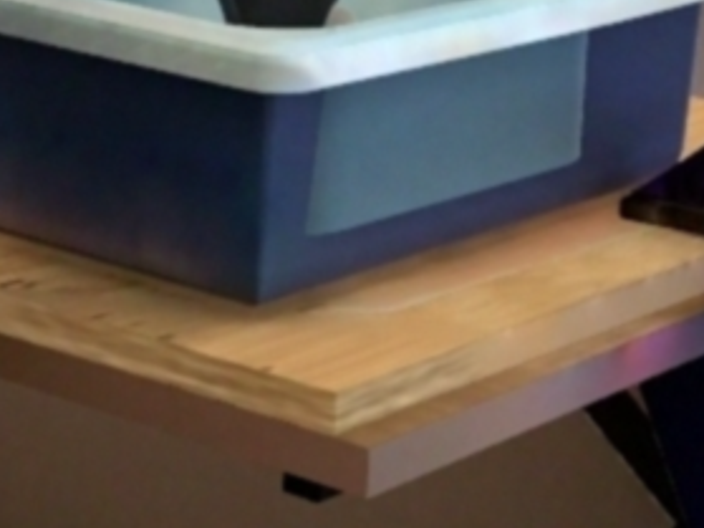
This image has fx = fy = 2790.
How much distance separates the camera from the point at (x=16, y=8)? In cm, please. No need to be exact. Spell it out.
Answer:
Eighty-one centimetres
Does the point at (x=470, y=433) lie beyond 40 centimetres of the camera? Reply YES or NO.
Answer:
YES
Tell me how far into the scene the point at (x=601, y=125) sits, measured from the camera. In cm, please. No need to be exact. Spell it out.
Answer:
Ninety-two centimetres
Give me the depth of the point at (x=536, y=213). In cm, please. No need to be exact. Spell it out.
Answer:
Ninety-one centimetres
